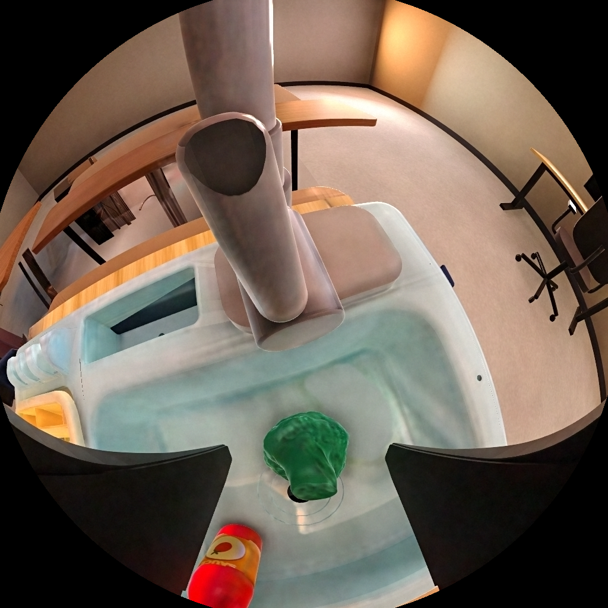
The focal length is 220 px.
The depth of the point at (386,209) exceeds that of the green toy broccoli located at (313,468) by 0.052 meters.
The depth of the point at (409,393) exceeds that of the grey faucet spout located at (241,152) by 0.105 meters.
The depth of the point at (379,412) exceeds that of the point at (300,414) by 0.022 meters.
